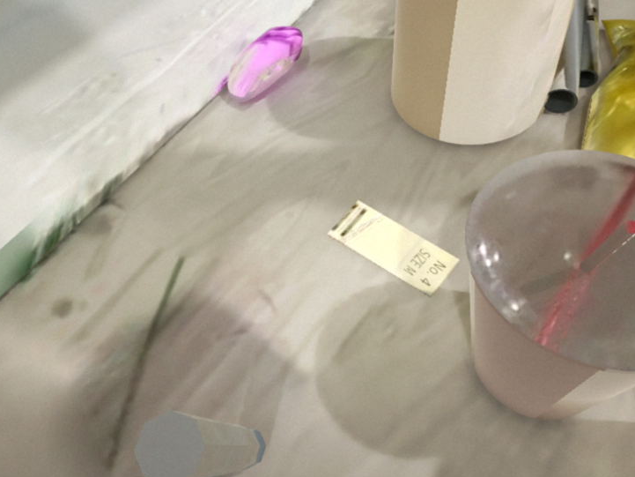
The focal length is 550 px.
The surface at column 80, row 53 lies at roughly 53.2 centimeters from the camera.
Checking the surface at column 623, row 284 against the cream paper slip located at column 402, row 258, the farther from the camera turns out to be the cream paper slip located at column 402, row 258.
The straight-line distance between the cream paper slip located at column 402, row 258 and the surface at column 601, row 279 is 18.1 centimeters.
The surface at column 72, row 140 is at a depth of 46.4 centimeters.
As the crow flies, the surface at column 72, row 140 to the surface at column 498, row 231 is 36.8 centimeters.
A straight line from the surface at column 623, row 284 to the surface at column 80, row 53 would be 51.0 centimeters long.
